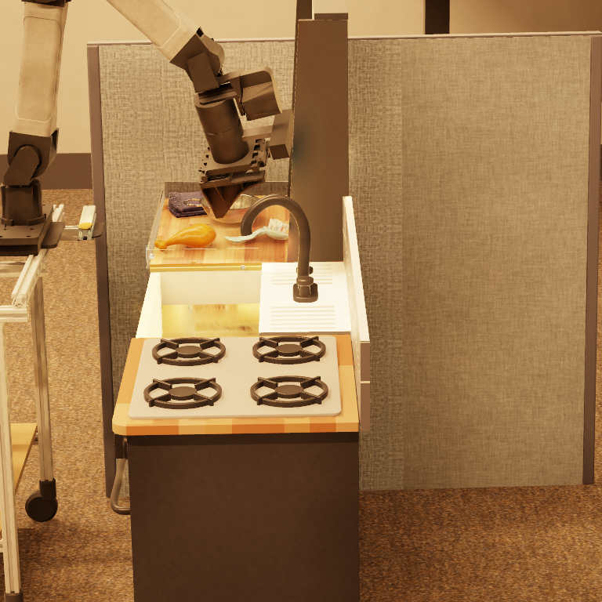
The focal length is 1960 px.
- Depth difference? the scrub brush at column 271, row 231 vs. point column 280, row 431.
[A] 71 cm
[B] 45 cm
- [A]
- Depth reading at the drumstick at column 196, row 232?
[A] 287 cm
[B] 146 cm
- [A]
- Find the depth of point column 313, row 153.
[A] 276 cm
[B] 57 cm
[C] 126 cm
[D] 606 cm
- [A]
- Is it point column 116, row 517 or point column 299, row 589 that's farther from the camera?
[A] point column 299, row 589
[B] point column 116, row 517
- [B]
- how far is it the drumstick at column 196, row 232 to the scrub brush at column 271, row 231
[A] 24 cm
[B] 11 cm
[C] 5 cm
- [B]
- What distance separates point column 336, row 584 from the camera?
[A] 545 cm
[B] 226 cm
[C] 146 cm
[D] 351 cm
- [B]
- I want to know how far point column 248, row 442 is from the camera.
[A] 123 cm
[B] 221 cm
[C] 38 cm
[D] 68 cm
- [B]
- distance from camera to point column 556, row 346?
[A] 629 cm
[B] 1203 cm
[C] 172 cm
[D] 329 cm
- [D]
